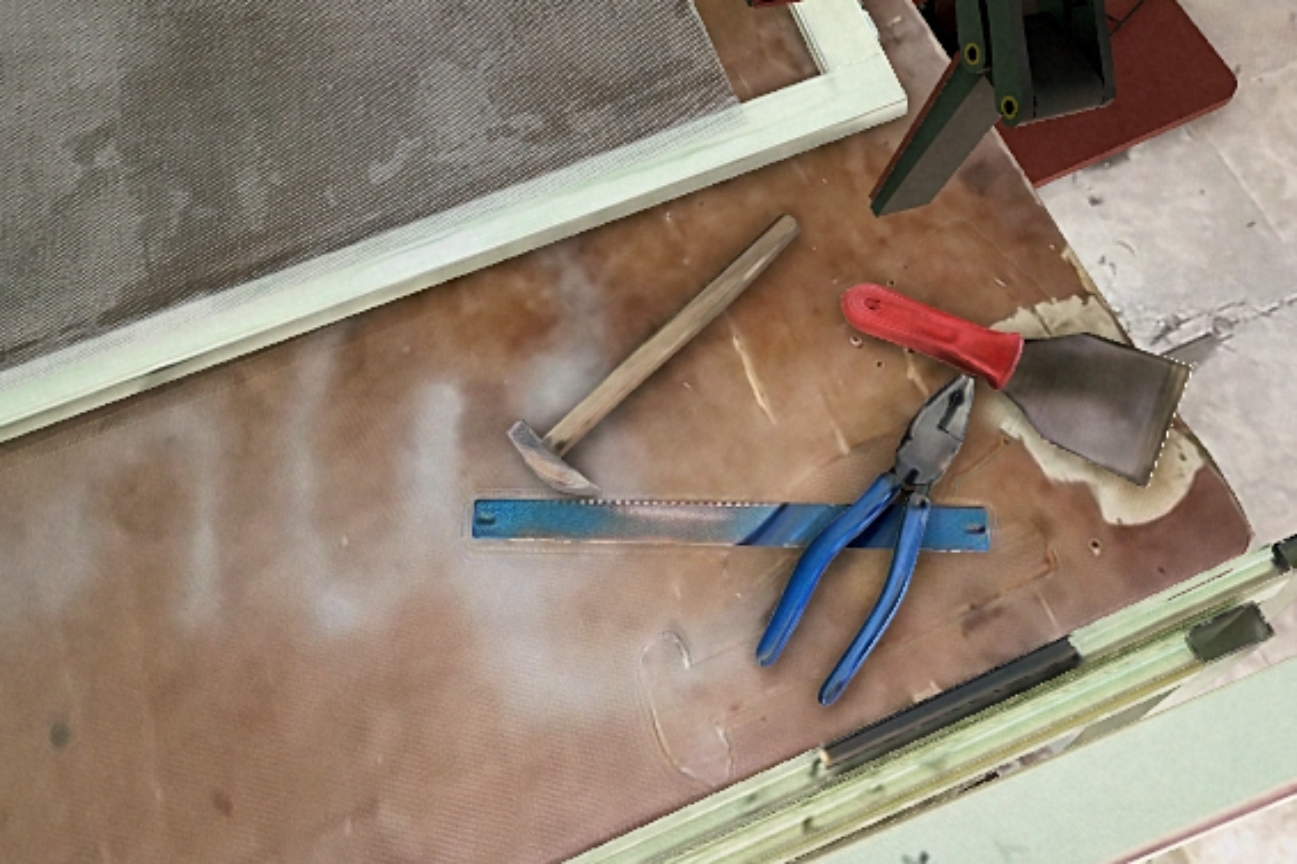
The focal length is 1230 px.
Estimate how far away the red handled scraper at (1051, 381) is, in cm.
72.0
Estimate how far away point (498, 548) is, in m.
0.77
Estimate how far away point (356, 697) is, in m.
0.74
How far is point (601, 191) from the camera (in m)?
0.83
